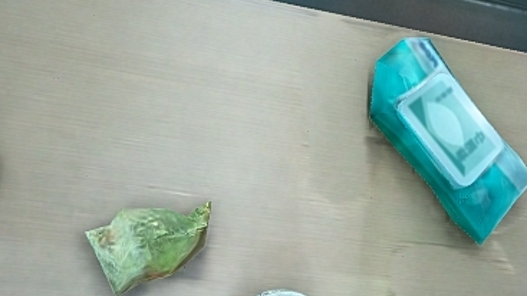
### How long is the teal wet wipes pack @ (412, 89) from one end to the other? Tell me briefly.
Approximately 189 mm.

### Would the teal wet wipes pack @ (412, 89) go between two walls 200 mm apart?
Yes.

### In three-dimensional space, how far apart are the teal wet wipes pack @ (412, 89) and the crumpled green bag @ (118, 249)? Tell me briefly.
291 mm or so.

